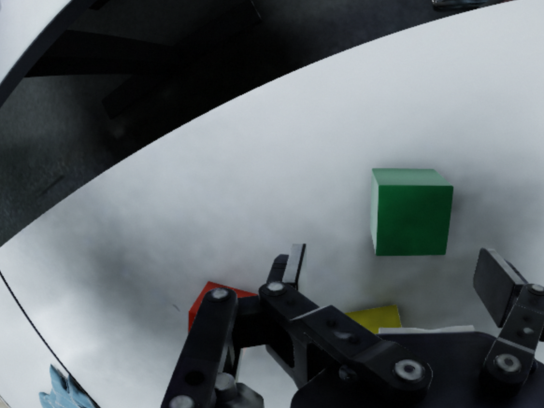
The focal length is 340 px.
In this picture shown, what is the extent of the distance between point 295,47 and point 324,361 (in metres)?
0.942

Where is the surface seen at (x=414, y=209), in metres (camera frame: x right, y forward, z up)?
(0.090, 0.200, -0.003)

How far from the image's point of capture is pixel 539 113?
0.201 m

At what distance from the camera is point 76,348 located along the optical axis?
39.8 cm

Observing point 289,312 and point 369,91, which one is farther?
point 369,91

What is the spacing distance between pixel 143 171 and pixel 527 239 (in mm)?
345

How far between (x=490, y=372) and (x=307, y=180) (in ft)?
0.686

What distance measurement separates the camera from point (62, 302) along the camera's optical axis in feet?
1.212

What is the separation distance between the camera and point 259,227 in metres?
0.279

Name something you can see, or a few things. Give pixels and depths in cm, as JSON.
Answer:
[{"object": "green block", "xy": [423, 214], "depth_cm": 20.0}]

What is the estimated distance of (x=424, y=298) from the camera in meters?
0.272

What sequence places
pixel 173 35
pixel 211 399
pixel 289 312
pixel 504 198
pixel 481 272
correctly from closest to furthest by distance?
pixel 211 399
pixel 289 312
pixel 481 272
pixel 504 198
pixel 173 35

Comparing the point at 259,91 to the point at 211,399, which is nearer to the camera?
the point at 211,399

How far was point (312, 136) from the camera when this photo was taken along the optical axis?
9.71 inches

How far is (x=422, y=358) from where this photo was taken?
7.5cm

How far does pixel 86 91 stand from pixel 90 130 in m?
0.145

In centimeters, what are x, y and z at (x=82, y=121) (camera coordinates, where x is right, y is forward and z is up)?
(-70.7, 110.0, 30.5)

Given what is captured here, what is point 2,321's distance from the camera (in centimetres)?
43.5
